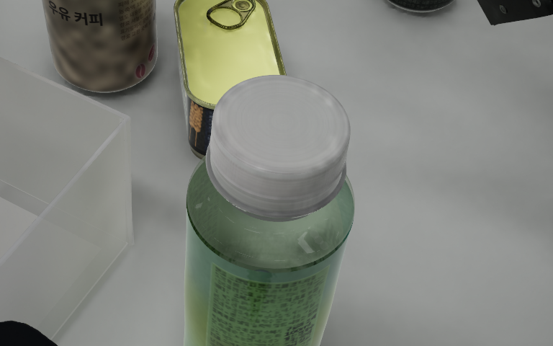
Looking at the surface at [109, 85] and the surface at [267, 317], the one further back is the surface at [109, 85].
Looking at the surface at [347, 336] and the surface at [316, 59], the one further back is the surface at [316, 59].
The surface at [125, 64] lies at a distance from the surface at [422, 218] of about 0.19 meters.
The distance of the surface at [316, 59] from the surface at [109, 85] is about 0.14 meters.
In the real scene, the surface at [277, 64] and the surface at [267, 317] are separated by 0.21 meters, point to point.
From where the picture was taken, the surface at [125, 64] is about 0.45 meters away.
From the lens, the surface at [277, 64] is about 0.43 meters away.
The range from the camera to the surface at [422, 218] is 0.43 meters.
